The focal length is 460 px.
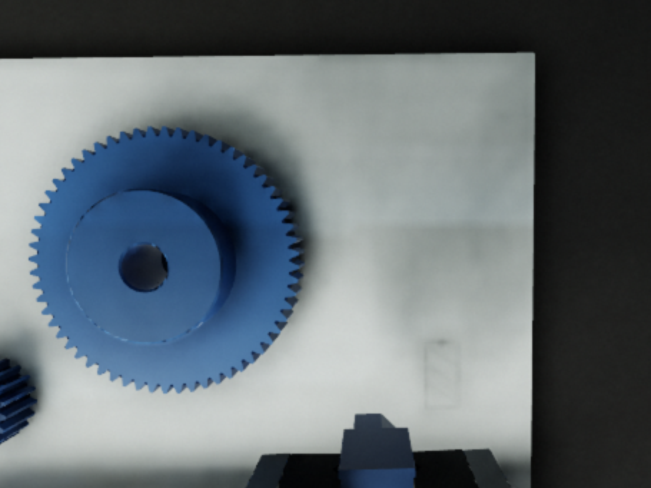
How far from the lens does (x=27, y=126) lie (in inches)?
4.90

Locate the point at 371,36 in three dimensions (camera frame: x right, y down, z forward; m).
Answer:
(0.012, -0.054, 0.121)

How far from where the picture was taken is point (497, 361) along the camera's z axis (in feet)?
0.378

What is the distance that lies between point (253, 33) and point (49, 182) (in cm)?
6.4

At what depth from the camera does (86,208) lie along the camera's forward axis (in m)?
0.114

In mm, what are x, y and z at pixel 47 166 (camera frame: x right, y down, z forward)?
(-68, -19, 125)

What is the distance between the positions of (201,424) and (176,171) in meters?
0.065

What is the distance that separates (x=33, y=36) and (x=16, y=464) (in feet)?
0.366

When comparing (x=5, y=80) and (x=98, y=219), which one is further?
(x=5, y=80)

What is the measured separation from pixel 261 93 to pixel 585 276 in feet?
0.322

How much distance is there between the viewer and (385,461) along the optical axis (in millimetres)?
73

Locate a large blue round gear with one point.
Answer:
[216, 328]

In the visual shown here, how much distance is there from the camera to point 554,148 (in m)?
0.117

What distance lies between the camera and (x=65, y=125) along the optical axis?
0.124 meters

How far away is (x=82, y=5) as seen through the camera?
0.128m

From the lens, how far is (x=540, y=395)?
121 mm
